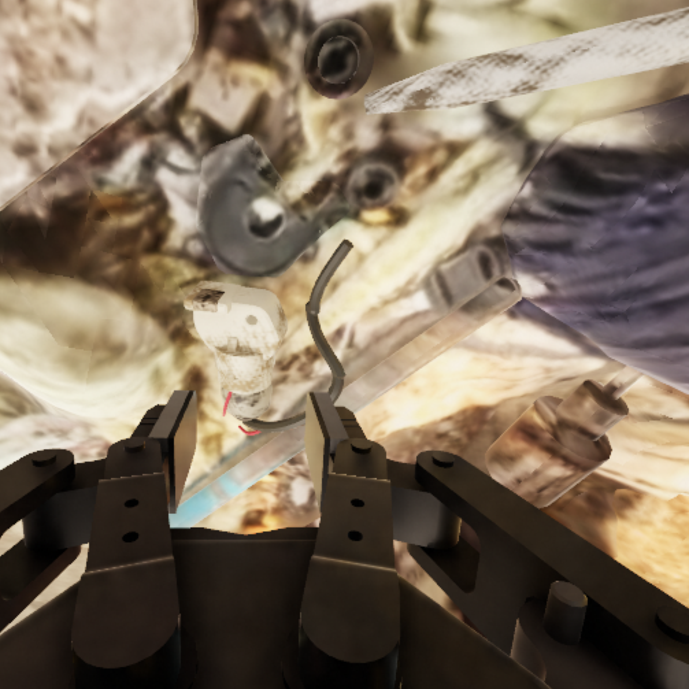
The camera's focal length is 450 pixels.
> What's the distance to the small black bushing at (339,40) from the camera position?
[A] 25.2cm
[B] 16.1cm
B
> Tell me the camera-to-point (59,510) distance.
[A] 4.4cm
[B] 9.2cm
B
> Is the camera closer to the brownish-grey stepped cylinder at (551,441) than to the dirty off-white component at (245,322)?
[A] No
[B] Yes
A
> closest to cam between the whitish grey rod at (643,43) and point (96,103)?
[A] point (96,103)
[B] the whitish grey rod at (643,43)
A
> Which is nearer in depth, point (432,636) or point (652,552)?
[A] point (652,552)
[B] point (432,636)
B
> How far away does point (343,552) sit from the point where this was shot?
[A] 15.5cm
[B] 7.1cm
B
